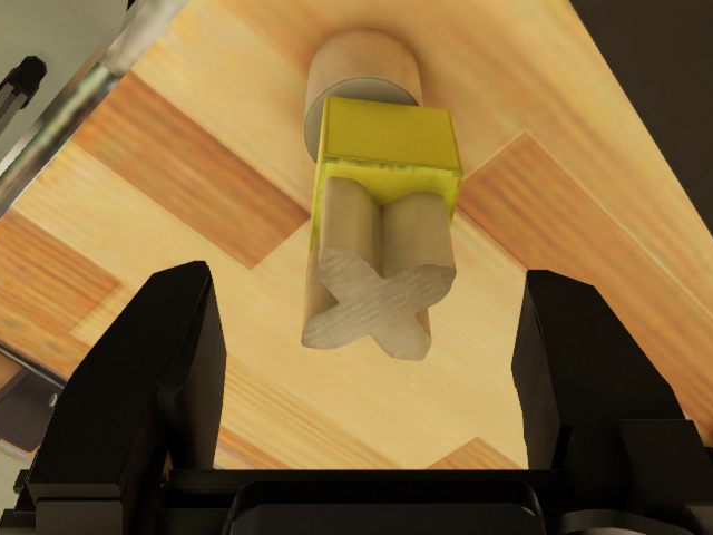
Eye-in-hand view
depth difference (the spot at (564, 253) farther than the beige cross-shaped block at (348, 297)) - 9.8 cm.
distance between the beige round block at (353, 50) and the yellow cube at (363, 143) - 3.7 cm.
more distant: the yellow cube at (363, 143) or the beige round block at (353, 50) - The beige round block.
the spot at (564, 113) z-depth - 22.0 cm.
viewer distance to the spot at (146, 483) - 10.9 cm.
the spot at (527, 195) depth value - 23.6 cm.
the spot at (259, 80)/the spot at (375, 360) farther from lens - The spot at (375, 360).
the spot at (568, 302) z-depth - 13.3 cm.
